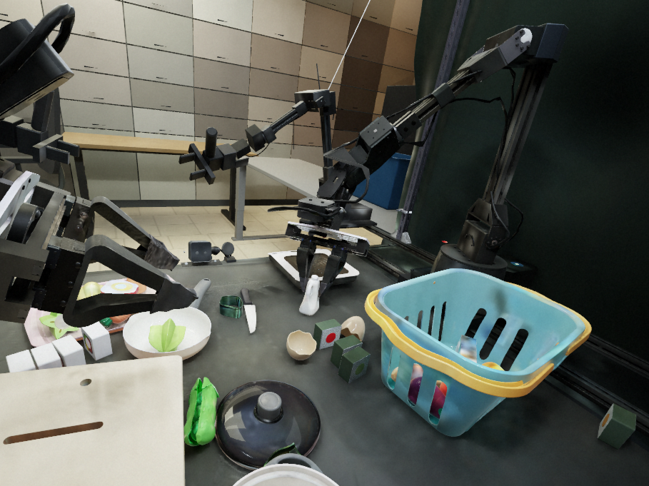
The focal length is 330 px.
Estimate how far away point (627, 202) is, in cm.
57.4
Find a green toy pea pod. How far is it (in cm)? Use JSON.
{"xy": [204, 429], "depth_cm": 32.9}
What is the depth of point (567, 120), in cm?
68.2
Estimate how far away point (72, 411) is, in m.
0.237
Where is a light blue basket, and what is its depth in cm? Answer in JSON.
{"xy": [463, 297], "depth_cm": 53.0}
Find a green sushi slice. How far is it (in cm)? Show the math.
Pixel: (623, 427)
Edge pixels: (607, 444), (626, 409)
Apparent size = √((626 − 607)² + (444 − 409)²) = 40 px
Actual size ≈ 5.0 cm
Depth = focal length × actual size ÷ apparent size = 330 × 5.0 ÷ 40 = 41.2 cm
